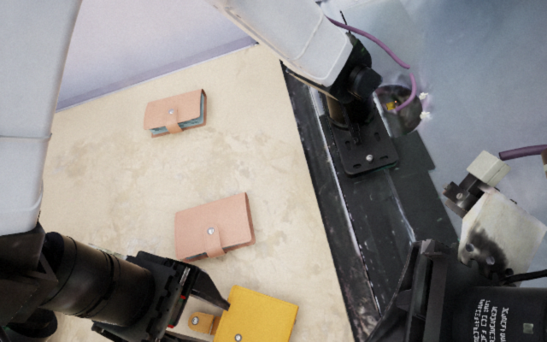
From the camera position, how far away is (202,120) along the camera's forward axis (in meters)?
0.620

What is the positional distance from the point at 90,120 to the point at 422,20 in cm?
63.7

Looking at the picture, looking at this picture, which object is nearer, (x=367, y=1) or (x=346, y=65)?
(x=346, y=65)

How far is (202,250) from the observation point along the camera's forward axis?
48.1cm

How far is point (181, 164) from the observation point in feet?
1.945

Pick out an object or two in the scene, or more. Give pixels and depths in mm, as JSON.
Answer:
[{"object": "pink card holder", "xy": [219, 221], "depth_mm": 496}]

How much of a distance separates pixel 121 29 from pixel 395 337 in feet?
2.268

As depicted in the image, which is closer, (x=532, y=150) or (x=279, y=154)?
(x=532, y=150)

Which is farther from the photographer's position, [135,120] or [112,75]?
[112,75]

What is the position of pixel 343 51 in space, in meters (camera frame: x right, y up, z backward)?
(0.071, 0.122, -0.370)

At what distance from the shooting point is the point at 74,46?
69.9 cm

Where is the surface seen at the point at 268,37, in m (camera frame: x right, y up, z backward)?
(-0.004, 0.112, -0.302)

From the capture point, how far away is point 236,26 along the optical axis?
0.723 m

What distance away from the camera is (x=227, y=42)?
0.750 m

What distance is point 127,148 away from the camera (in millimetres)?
644

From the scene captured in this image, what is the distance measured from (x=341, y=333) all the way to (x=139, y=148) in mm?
447

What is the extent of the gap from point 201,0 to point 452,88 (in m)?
0.461

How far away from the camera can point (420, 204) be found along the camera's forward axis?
1.472 feet
